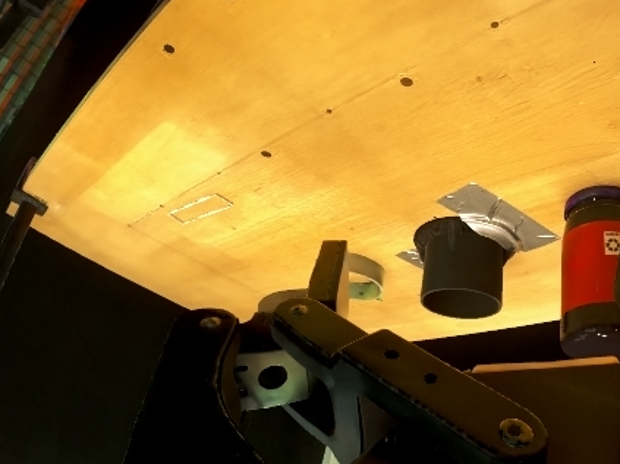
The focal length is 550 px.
> Please tell me the depth of the tape roll at pixel (362, 289) as seen from the camera.
A. 1.35 m B. 0.33 m C. 0.67 m
C
> Say the depth of the black round holder at pixel (456, 283).
A. 0.33 m B. 0.47 m
B
> Given the point at (254, 352) and the point at (141, 258), return the one farther from the camera.
A. the point at (254, 352) B. the point at (141, 258)
B
> Taking depth into account, what's the distance between the tape roll at pixel (362, 289) and the black round holder at pixel (456, 283)?
A. 0.21 m B. 0.04 m C. 0.09 m D. 0.45 m
A
> Is the point at (110, 192) at less than 1 m from the camera?
A. Yes B. No
A
